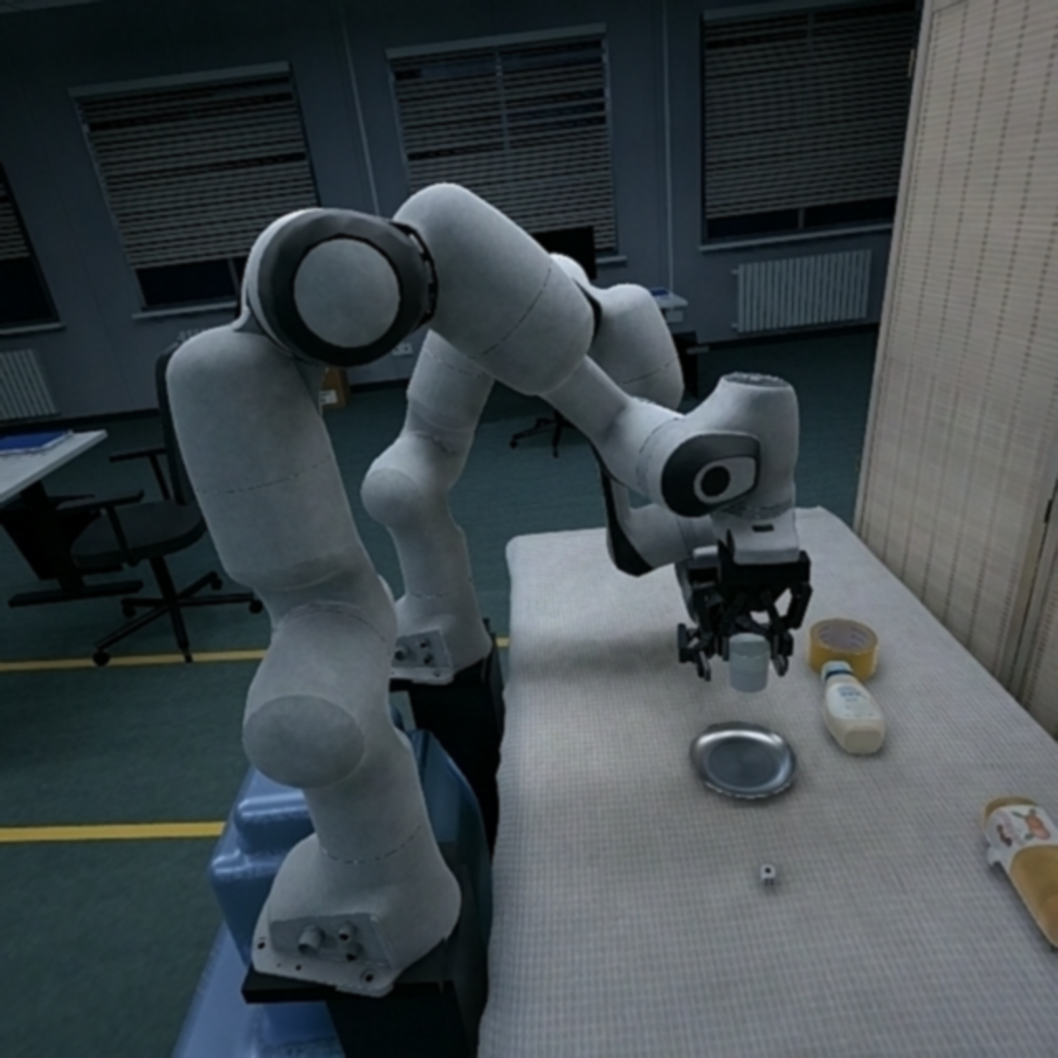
How long is the mayonnaise bottle at (857, 724) from one end to the other, in meters? about 0.124 metres
If you stretched a string from the tape roll at (850, 647) straight to the silver metal plate at (741, 754), how long would it be, in meters? about 0.306 metres
Before I do anything, I need to know how wide the mayonnaise bottle at (857, 724) is. I need it in meters. about 0.075 metres
0.3 metres wide hole, the silver metal plate pass or not
(Y/N) Y
depth check: the mayonnaise bottle at (857, 724) vs the tape roll, which is farther the tape roll
Estimate depth: the silver metal plate. I need it in meters. about 0.971 metres
